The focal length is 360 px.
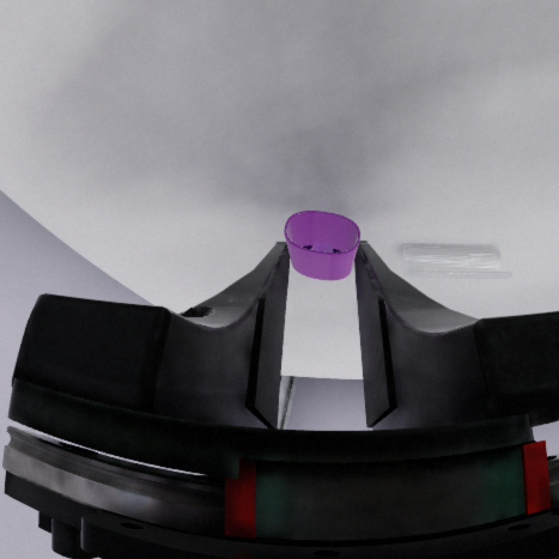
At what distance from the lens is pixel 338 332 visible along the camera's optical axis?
299 millimetres

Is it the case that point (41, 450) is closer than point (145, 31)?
Yes

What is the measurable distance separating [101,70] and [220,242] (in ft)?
0.389

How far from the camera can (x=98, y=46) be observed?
106mm

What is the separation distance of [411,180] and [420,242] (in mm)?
43

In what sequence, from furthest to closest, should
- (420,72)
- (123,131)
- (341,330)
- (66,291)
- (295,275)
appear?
(66,291) > (341,330) > (295,275) > (123,131) > (420,72)

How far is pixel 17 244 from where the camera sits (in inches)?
11.07

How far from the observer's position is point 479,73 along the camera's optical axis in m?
0.082

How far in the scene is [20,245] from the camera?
0.932 feet

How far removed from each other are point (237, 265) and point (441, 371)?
0.194 metres

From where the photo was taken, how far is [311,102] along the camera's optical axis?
111 millimetres

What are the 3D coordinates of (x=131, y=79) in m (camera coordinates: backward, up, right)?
(-0.118, 0.075, -0.061)

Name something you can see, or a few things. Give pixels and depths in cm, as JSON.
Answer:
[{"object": "purple pen cap", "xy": [330, 237], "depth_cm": 14.4}]

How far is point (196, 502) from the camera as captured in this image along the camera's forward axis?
0.113 feet

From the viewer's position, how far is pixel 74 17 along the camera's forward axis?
95 millimetres

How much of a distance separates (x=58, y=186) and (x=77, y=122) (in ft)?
0.251

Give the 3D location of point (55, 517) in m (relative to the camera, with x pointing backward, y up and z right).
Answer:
(-0.033, -0.030, -0.029)

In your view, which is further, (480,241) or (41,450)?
(480,241)
